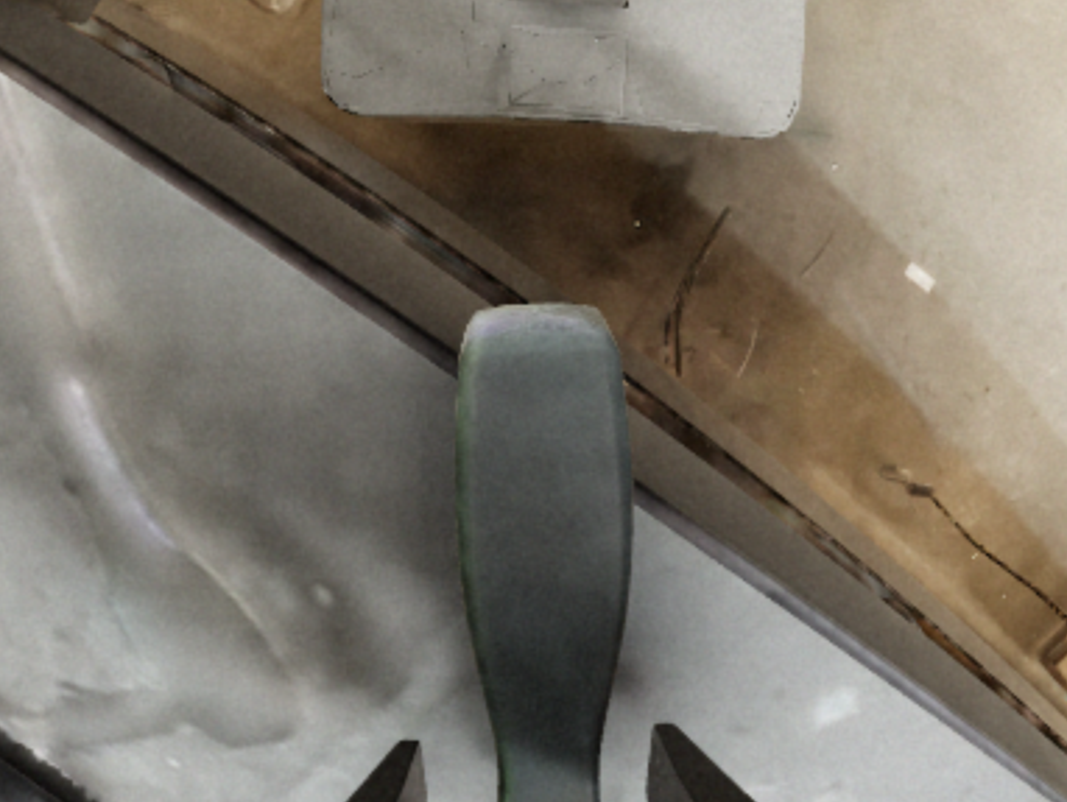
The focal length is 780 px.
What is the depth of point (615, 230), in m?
1.017
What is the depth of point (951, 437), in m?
1.125
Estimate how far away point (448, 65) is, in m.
0.711
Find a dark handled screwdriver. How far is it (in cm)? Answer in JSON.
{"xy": [537, 501], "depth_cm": 8.4}
